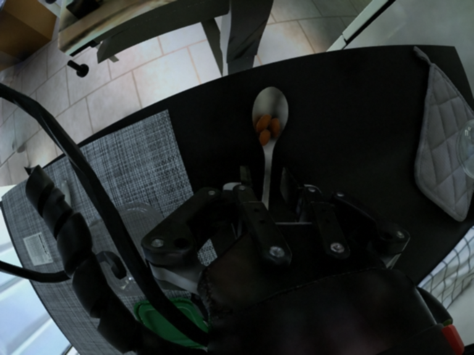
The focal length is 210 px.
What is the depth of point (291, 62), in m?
0.192
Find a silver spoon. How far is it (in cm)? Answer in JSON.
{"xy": [273, 106], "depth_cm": 18.8}
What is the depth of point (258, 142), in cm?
19.7
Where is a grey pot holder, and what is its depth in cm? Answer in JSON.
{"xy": [442, 167], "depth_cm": 19.7}
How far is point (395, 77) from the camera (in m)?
0.197
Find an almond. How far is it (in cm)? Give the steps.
Pixel: (262, 124)
Edges: (258, 132), (268, 114)
Span in pixels = √((268 − 258)² + (132 − 114)²) = 21 px
True span ≈ 1.9 cm
Depth = focal length × true span ÷ span in pixels = 210 × 1.9 ÷ 21 = 19.0 cm
